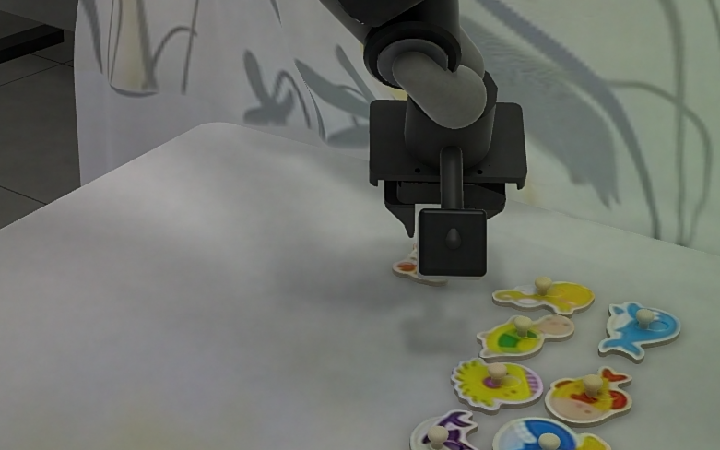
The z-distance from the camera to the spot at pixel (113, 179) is 109.8 centimetres.
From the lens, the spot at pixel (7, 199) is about 275.0 centimetres away.
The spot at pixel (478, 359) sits 86.6 centimetres from the camera.
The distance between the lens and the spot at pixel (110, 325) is 89.5 centimetres.
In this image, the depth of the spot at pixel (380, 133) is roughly 89.7 centimetres.
